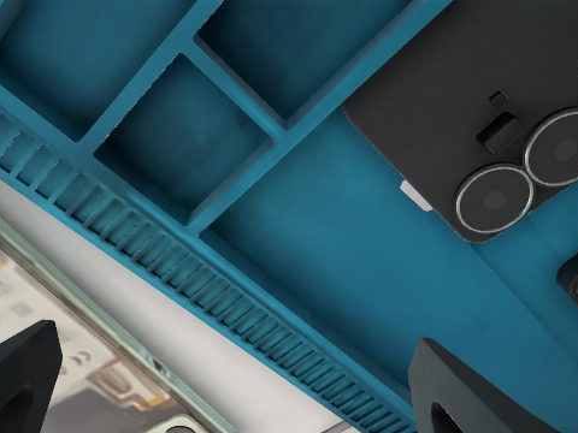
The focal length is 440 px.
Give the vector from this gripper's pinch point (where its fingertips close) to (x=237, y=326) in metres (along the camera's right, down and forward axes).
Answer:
(-0.007, 0.009, 0.056)

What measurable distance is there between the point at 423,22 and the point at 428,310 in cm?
10.3

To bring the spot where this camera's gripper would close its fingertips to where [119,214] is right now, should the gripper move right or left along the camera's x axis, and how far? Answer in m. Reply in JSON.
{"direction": "left", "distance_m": 0.042}

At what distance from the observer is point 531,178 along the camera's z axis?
13.9 cm

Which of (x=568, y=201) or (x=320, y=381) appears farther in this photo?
(x=320, y=381)

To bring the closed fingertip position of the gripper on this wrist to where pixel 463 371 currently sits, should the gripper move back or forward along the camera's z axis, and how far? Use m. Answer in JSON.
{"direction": "back", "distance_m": 0.017}

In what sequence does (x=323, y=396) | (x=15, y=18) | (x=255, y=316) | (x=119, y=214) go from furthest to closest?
(x=323, y=396) → (x=255, y=316) → (x=119, y=214) → (x=15, y=18)

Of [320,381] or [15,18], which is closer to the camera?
[15,18]

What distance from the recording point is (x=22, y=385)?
0.09 meters

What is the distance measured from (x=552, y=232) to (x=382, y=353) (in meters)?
0.07

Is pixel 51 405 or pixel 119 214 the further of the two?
pixel 51 405

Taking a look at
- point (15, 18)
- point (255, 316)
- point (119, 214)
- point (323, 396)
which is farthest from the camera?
point (323, 396)

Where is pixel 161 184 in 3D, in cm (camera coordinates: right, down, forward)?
(-4.0, -1.0, 13.8)

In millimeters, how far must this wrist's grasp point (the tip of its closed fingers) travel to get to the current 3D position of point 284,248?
48

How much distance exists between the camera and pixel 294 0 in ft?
0.38

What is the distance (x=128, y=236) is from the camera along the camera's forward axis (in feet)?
0.47

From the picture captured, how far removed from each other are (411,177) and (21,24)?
11.7cm

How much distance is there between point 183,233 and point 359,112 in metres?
0.06

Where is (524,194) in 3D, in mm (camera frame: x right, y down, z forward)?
(73, -7, 141)

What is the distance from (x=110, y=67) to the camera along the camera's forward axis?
0.394 feet

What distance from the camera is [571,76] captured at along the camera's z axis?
12.5 centimetres

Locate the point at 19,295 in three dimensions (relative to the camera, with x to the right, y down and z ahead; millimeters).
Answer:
(-92, 27, 148)

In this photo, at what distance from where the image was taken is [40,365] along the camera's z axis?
98mm

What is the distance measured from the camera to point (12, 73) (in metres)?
0.12

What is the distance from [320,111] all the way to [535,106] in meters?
0.06

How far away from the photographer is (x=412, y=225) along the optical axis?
150 mm

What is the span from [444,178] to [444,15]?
0.154 ft
